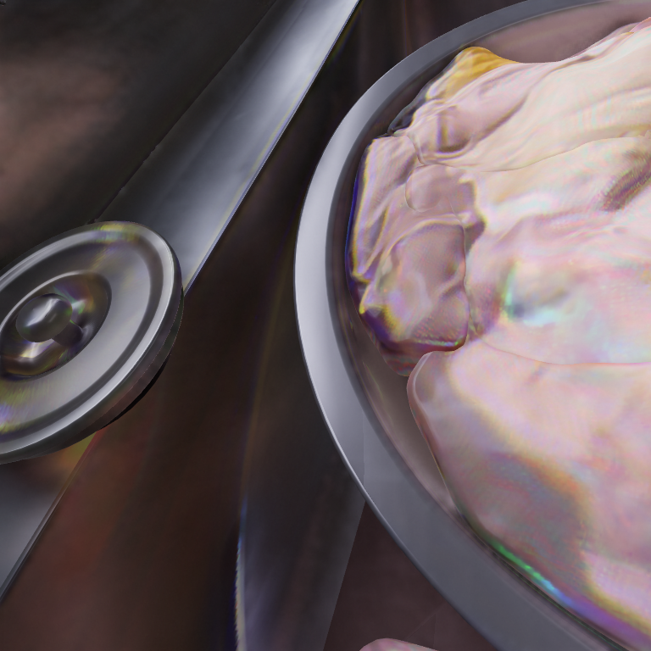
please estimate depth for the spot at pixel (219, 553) 0.188m.
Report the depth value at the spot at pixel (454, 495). 0.144m.
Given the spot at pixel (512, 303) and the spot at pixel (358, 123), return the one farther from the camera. The spot at pixel (358, 123).
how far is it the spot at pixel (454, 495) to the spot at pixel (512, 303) 0.075m.
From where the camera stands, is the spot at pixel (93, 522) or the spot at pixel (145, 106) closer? The spot at pixel (93, 522).
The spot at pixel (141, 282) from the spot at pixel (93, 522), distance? 0.076m.
